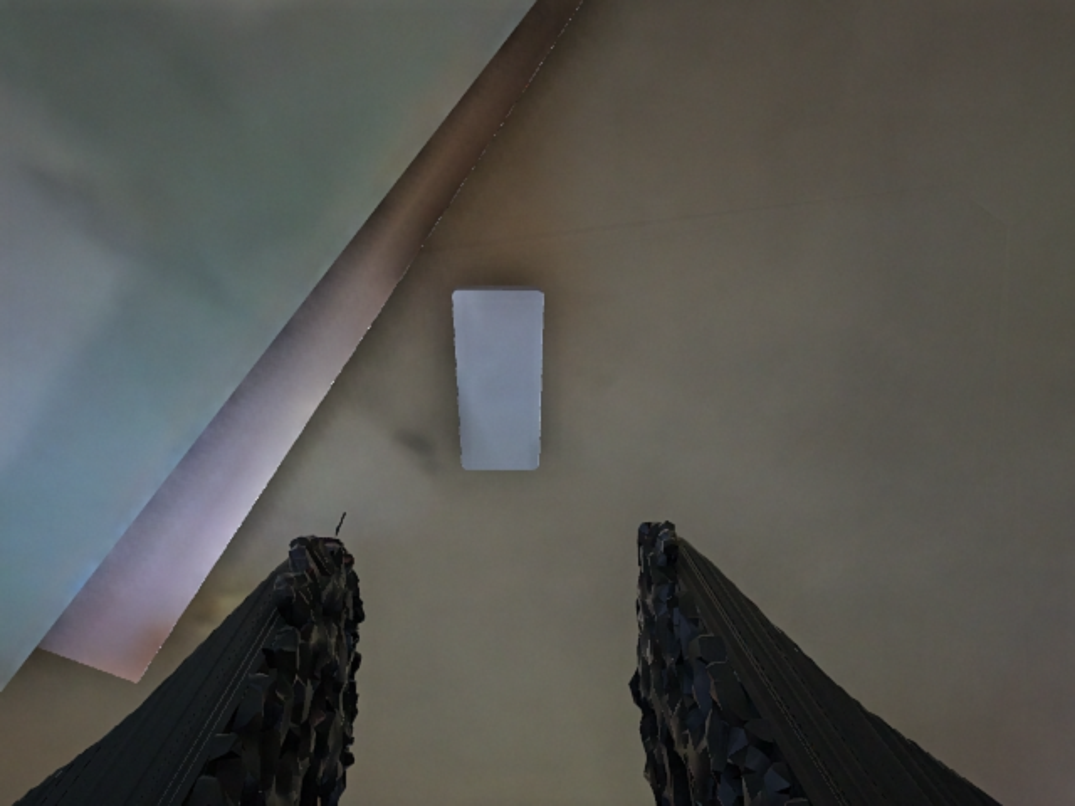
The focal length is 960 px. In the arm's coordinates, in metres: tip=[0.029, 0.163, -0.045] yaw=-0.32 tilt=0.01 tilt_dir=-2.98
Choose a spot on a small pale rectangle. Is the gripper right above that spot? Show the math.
Small pale rectangle: at (496, 395)
Spot straight below the gripper: (494, 356)
Gap right in the image ≈ 0.000 m
Gap up in the image ≈ -0.006 m
Image right, in the arm's axes = (cos(yaw), sin(yaw)) = (cos(-0.32), sin(-0.32)) = (0.949, -0.315)
Image up, in the arm's axes = (-sin(yaw), cos(yaw)) = (0.315, 0.949)
Move = gap right × image right + gap up × image up = 0.000 × (0.949, -0.315) + (-0.006) × (0.315, 0.949) = (-0.002, -0.006) m
New position = tip + move = (0.029, 0.163) + (-0.002, -0.006) = (0.027, 0.157) m
Length of the move = √((-0.002)² + (-0.006)²) = 0.006 m
Lined up (within 0.02 m)? 0.006 < 0.02, so yes
